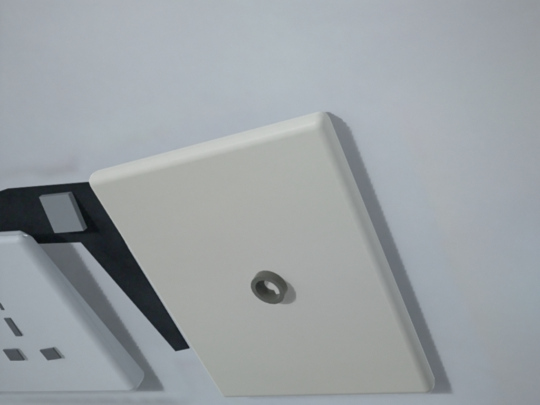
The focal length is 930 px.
In this picture, how far from the camera is the point at (256,77)?
a: 34.7 cm b: 22.1 cm c: 14.1 cm
Answer: b
As seen in the photo, which lies farther from the camera: the point at (27,133) or the point at (507,65)?
a: the point at (507,65) b: the point at (27,133)
Answer: b
distance from camera to the cream wall plate at (258,252)?
a: 54.2 cm b: 24.9 cm
Answer: b
Work out how far the point at (355,265) is from the camera's viewpoint.
a: 37.1 cm b: 23.8 cm
Answer: b
Which is nearer to the camera, would you say: the point at (276,71) or the point at (94,136)?
a: the point at (94,136) b: the point at (276,71)
Answer: b
the depth at the point at (128,381)?
a: 18.8 cm b: 11.3 cm c: 6.8 cm d: 31.1 cm
Answer: d
